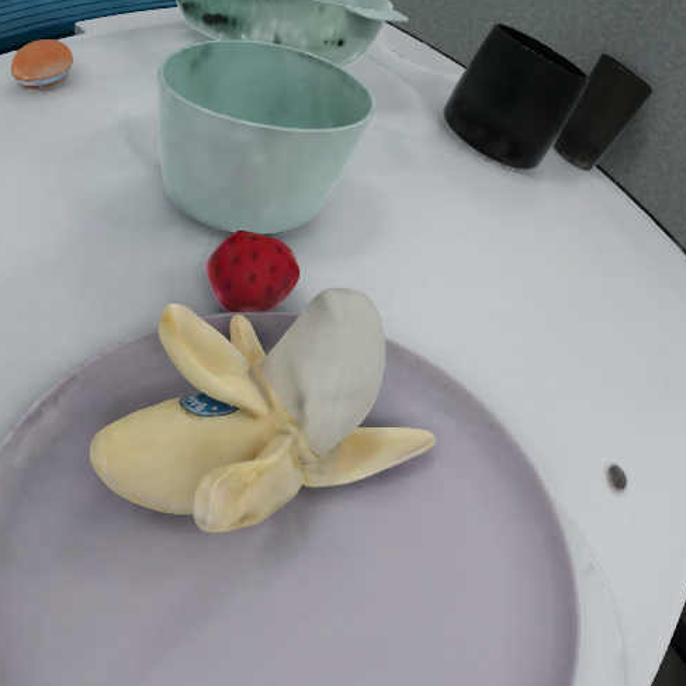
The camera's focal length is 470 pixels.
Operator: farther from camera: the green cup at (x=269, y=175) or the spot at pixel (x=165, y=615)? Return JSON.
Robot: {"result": "green cup at (x=269, y=175)"}
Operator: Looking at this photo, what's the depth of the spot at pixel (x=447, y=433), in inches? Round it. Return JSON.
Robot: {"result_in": 9}
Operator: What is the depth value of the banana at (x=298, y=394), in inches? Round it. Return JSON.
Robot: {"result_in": 6}
